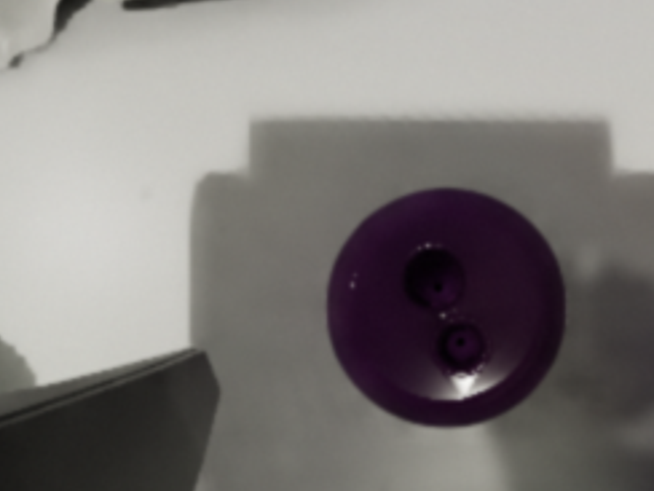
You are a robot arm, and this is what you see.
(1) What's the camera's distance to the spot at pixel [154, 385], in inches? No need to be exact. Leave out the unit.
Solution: 4
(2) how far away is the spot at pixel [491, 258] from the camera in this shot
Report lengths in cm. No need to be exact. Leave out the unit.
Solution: 12
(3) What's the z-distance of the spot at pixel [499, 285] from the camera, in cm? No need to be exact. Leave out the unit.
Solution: 12
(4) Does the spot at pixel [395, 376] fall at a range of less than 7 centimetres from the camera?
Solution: no
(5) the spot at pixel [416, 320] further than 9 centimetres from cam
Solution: yes
